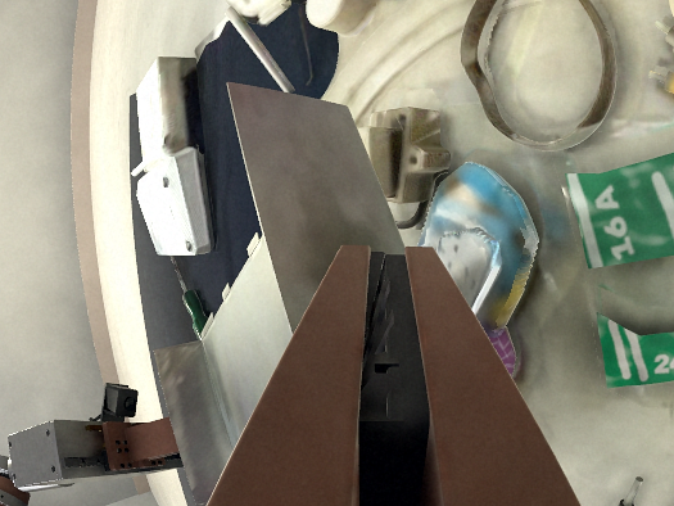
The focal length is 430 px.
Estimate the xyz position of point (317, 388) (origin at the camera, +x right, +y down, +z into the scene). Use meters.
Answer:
(-0.001, 0.010, 0.029)

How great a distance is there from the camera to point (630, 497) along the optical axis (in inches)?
5.41

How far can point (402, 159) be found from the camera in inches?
8.13

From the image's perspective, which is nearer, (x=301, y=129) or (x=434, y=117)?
(x=301, y=129)

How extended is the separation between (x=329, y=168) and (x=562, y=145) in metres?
0.109

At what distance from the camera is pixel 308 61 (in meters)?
0.346

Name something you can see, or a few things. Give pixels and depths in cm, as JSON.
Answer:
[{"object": "white box", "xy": [172, 125], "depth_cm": 52.9}, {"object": "grey band", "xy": [483, 9], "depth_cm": 16.5}]

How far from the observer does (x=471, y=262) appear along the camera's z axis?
0.183 m

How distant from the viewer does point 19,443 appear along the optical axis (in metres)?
0.250

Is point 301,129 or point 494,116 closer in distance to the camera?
point 301,129

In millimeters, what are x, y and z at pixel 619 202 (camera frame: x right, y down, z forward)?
(101, -21, 129)

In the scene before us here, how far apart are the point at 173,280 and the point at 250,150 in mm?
734

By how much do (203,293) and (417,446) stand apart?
639mm

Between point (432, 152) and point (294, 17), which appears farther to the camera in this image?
point (294, 17)

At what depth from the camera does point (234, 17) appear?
296 mm

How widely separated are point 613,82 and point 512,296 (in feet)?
0.333

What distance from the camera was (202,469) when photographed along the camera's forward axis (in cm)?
26.4

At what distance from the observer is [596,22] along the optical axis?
12.9 cm
